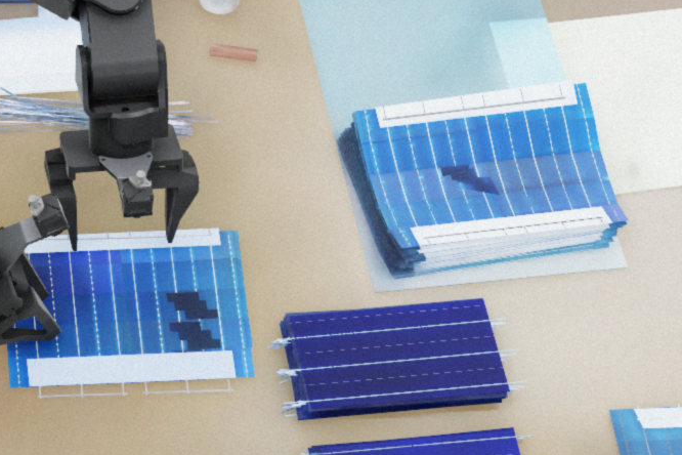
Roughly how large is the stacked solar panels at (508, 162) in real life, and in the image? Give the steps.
Real size: about 21.9 cm
Edges: (370, 182), (600, 150)
Apparent size = sqrt((600 - 370)^2 + (182 - 150)^2) = 232 px
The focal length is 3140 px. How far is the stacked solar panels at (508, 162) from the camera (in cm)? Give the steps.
Depth = focal length * real size / apparent size = 3140 * 21.9 / 232 = 296.4 cm
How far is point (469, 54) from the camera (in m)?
3.00
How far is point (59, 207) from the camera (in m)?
2.65
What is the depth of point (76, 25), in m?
3.00
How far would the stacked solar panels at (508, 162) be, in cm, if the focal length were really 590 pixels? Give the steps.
Depth = focal length * real size / apparent size = 590 * 21.9 / 232 = 55.7 cm
